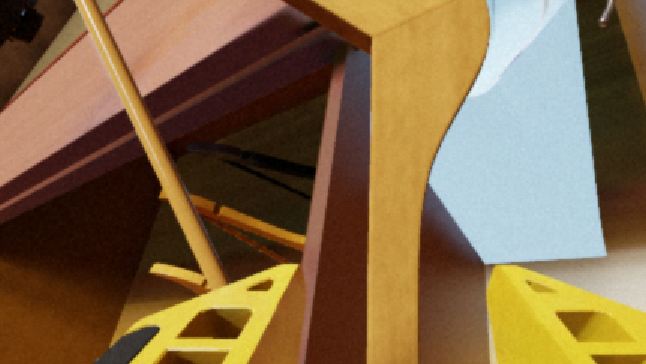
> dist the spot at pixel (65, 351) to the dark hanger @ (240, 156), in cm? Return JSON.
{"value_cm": 116.3}
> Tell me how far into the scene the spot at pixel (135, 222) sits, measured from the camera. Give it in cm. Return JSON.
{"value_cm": 157.9}
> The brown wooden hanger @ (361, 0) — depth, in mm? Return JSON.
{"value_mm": 160}
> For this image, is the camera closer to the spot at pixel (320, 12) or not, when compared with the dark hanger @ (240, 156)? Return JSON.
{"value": true}
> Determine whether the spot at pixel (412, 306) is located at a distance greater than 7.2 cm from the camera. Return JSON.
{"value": true}
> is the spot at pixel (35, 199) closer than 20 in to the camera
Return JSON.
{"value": false}
